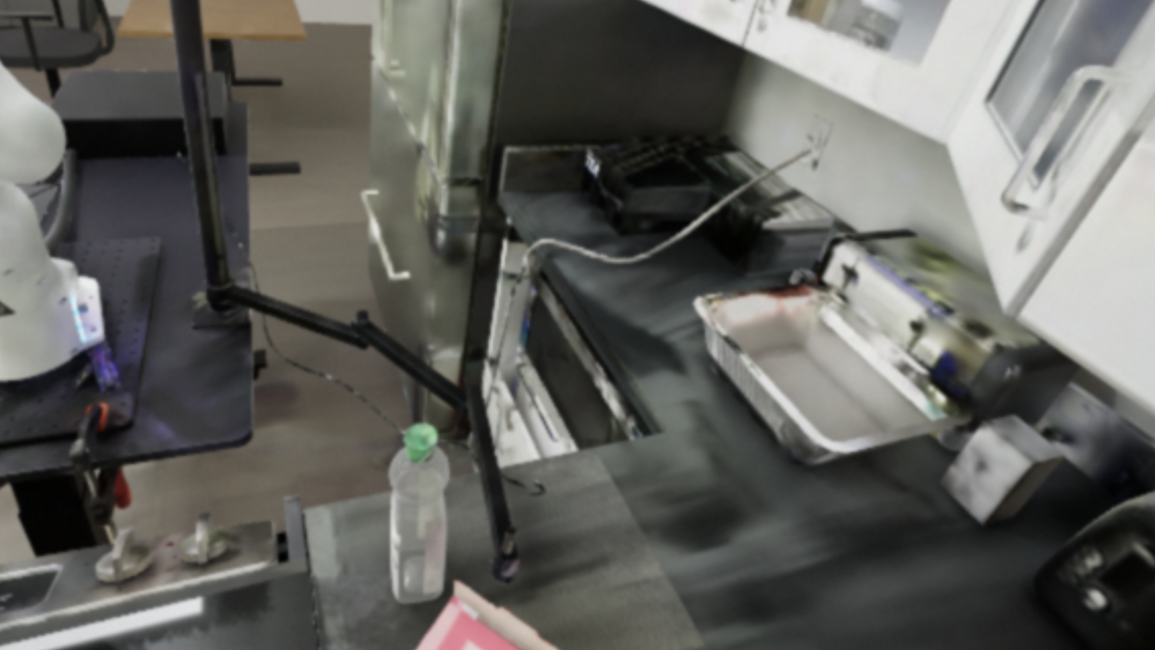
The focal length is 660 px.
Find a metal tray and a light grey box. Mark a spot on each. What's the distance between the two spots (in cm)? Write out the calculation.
Metal tray: pixel (820, 393), depth ~ 105.7 cm
Light grey box: pixel (1023, 454), depth ~ 82.1 cm
Gap in the image plane ~ 14.2 cm
Depth gap = 105.7 - 82.1 = 23.6 cm
Straight-line distance = sqrt(gap in the image plane**2 + depth gap**2) = sqrt(14.2**2 + 23.6**2) = 27.5 cm
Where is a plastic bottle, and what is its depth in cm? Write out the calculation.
Location: (409, 563)
Edges: (390, 524), (445, 524)
Size in the image = 445 - 390 = 55 px
True size ~ 5.2 cm
Distance = focal length * true size / size in the image = 660 * 5.2 / 55 = 62.4 cm
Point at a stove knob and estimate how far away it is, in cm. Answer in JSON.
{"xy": [127, 561], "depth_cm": 68.8}
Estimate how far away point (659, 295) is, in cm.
123.9
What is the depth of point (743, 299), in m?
1.087
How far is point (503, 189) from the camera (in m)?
1.511
